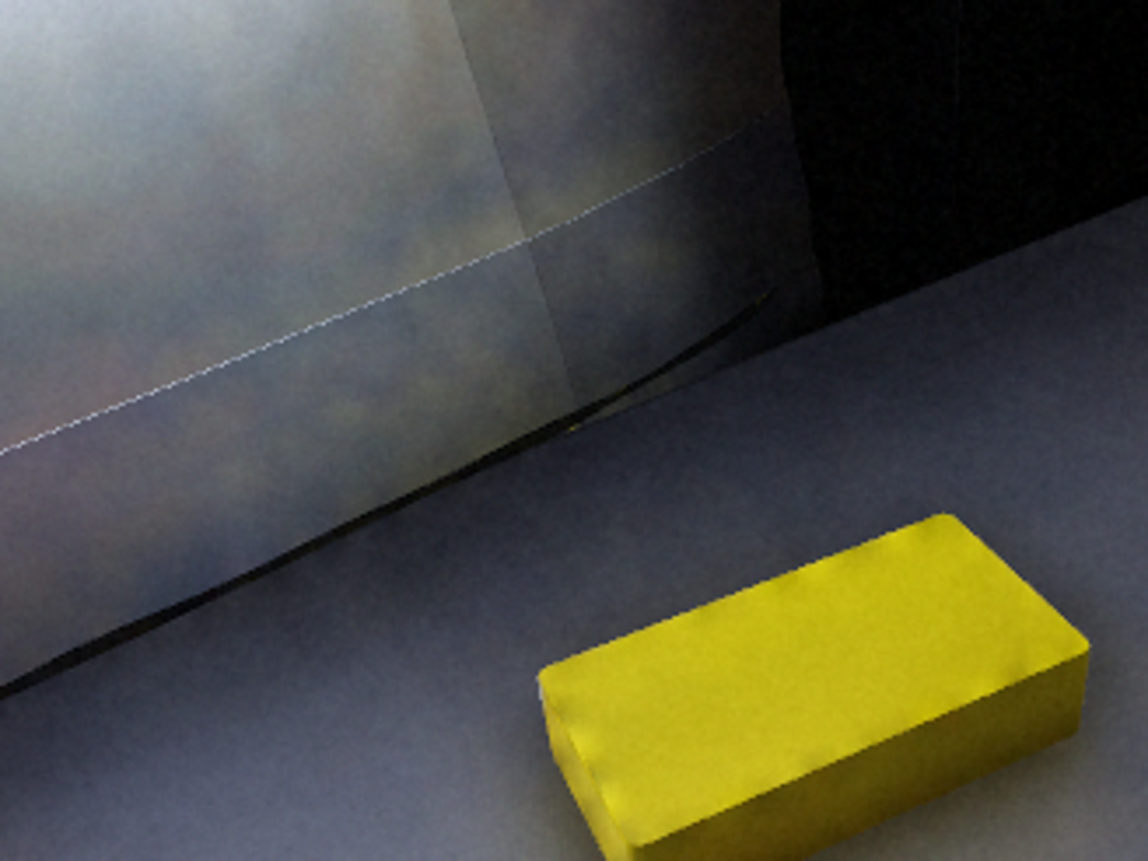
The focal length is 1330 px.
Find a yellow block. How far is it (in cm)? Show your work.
Pixel: (911, 680)
Edges: (581, 805), (1039, 597)
Size in pixels = √((1039 - 581)² + (805 - 597)²) = 503 px
Real size ≈ 6.1 cm
Distance from the camera = focal length · real size / size in pixels = 1330 · 6.1 / 503 = 16.1 cm
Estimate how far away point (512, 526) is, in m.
0.209
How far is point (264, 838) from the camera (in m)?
0.164
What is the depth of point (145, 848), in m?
0.165
